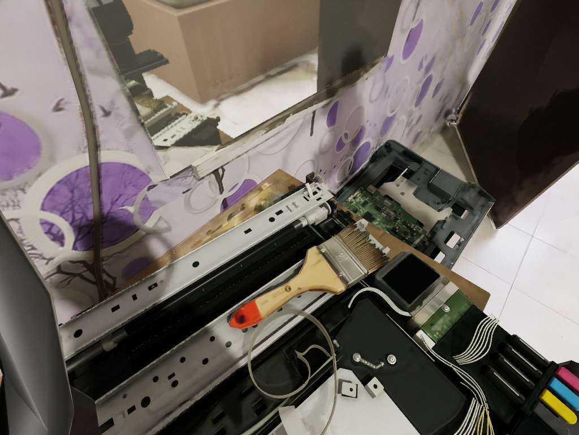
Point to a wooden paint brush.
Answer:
[342,262]

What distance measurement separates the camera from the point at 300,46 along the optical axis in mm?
411

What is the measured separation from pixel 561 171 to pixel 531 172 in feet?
0.430

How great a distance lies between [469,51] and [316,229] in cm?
139.7

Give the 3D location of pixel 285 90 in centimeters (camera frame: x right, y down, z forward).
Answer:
(-0.7, -20.9, 43.8)

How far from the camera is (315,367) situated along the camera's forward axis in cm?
25.7

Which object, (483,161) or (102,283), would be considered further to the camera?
(483,161)

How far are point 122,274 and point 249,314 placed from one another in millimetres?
234

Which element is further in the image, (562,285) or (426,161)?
(562,285)

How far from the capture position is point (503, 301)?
99.2cm

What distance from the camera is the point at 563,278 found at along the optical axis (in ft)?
3.409

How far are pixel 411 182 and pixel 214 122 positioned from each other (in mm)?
673

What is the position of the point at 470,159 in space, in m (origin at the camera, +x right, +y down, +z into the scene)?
(0.992, -0.318, 1.463)

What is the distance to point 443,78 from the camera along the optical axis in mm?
1133

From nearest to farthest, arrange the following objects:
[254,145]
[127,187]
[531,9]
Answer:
[127,187] < [254,145] < [531,9]

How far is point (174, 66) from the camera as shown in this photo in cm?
28.8

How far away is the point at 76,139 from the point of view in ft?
0.851

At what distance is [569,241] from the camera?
1143 mm

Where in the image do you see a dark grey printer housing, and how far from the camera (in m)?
(405, 166), 0.858 m
